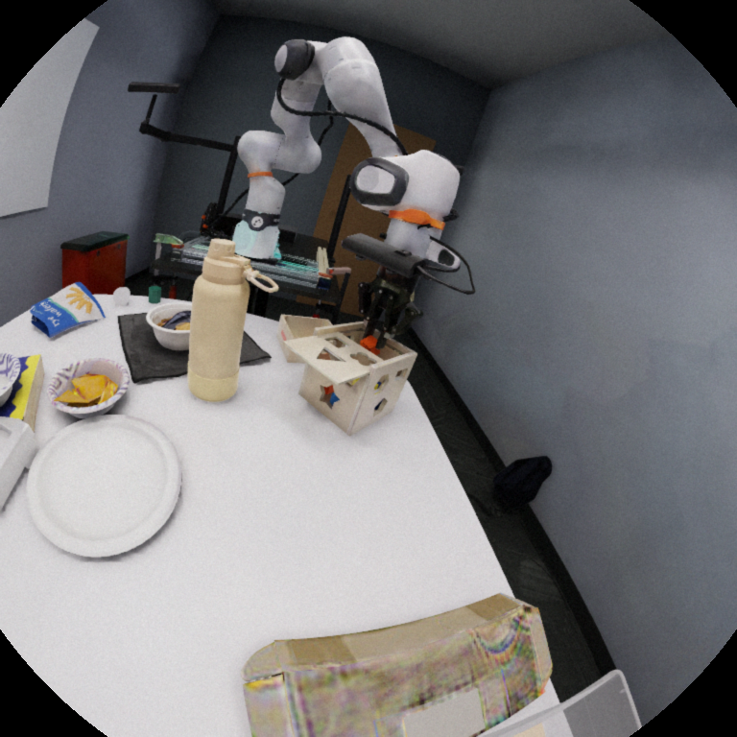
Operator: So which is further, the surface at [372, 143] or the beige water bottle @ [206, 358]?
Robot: the surface at [372, 143]
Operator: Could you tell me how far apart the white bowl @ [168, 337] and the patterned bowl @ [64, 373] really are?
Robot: 225 mm
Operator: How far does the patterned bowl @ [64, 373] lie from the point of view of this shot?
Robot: 342 mm
